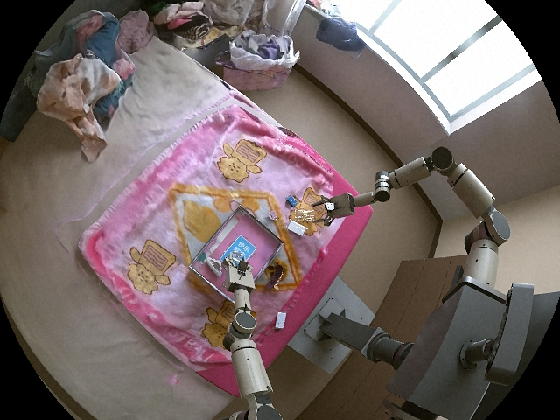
### Work out how far the grey box @ column 255, row 220 is from the camera's viewpoint.
~81.2 cm

### Depth check: which is nearer the camera, the surface at column 212, row 267 or the surface at column 241, row 301?
The surface at column 241, row 301

### What's the range from the camera to the surface at column 221, row 240?
~76.4 cm

### what depth is the surface at column 279, row 243 at
~83.0 cm

### If you measured straight from the surface at column 181, row 235 to the grey box @ column 255, row 220 with a ruler, what would you get?
~30.7 cm

